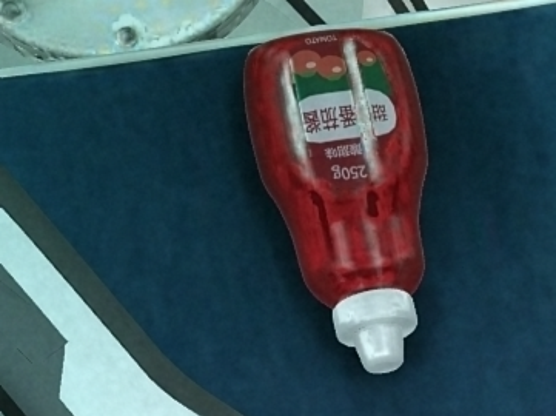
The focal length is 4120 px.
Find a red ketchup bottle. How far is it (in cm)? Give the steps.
Position in the image: (364, 130)
Opposite edges: (262, 180), (426, 151)
Size in the image = √((426 − 262)² + (180 − 151)²) = 167 px
Actual size ≈ 8.3 cm
Distance = focal length × actual size / size in the image = 4120 × 8.3 / 167 = 204.8 cm
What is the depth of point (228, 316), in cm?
204.3
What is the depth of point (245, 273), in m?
2.05
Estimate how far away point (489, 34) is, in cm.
209.8
